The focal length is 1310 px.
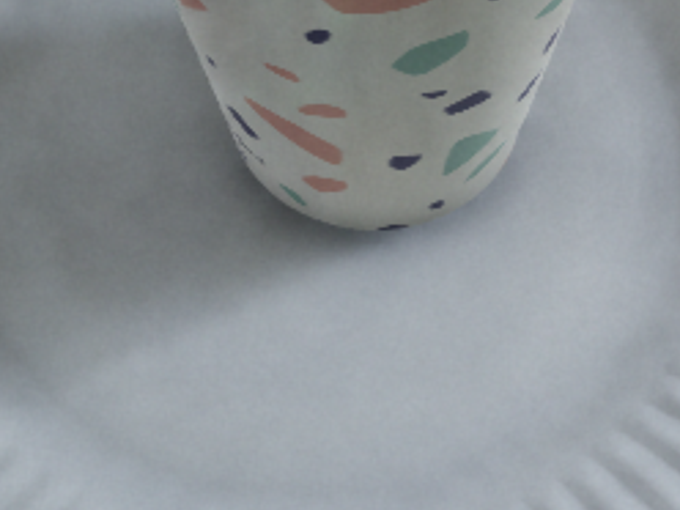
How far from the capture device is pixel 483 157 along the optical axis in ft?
0.785

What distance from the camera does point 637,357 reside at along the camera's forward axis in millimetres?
244

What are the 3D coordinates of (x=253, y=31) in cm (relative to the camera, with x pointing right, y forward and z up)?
(-1.2, 18.9, 3.2)

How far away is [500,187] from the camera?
26.1 centimetres

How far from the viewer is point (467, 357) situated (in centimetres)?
24.6

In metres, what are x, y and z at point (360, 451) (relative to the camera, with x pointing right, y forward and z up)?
(0.004, 0.239, -0.036)

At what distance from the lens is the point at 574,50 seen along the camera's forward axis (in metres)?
0.274

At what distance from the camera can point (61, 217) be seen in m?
0.259

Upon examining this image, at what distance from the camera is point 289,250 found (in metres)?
0.256

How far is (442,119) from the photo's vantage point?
0.211 m

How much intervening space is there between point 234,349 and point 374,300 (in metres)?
0.028

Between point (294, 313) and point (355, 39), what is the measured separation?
0.081 meters

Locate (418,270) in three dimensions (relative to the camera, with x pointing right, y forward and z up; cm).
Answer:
(1.5, 25.4, -0.3)

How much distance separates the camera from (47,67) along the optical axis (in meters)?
0.275

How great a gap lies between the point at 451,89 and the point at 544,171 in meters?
0.066
